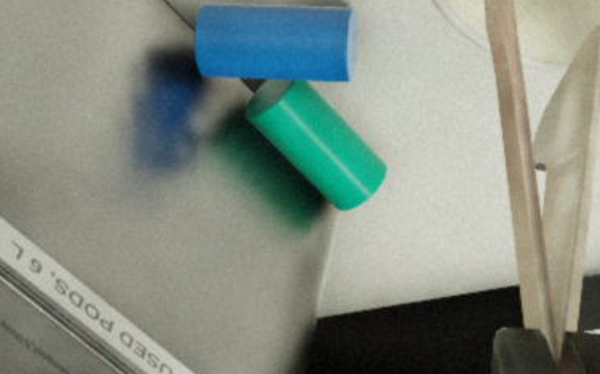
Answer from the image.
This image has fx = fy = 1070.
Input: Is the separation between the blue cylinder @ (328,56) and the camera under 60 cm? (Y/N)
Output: Y
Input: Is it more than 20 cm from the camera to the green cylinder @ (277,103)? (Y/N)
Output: Y
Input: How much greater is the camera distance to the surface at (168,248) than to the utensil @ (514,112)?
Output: About 17.9 cm
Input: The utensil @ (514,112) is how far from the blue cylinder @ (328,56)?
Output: About 21.8 cm
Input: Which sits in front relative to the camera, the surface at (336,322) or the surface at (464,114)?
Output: The surface at (464,114)
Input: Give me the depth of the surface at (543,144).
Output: About 24.6 cm
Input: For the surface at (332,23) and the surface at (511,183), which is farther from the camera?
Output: The surface at (332,23)
